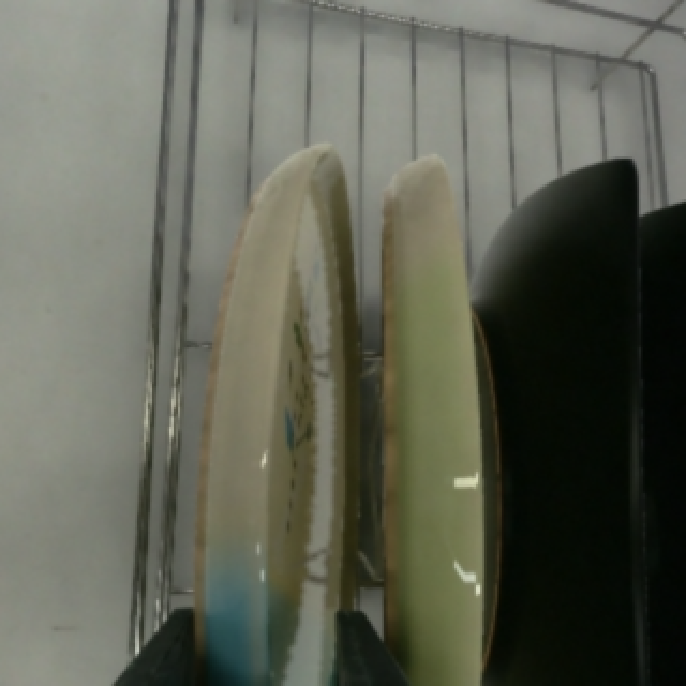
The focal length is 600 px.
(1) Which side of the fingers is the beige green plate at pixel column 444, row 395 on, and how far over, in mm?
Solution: 32 mm to the right or so.
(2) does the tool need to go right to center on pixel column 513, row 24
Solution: yes
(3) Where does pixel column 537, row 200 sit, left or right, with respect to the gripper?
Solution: Right.
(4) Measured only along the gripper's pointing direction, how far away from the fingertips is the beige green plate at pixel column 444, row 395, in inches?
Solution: The beige green plate at pixel column 444, row 395 is 0.7 in ahead.
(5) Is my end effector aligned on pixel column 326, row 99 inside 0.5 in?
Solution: no
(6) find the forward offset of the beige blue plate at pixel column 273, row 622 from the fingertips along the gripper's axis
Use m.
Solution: 0.005 m or so.
